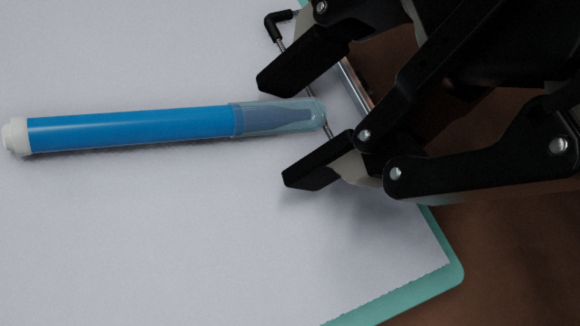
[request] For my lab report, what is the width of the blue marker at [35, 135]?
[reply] Roughly 0.014 metres.
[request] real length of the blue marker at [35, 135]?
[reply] Roughly 0.095 metres.
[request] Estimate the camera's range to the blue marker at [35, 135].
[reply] Roughly 0.204 metres.
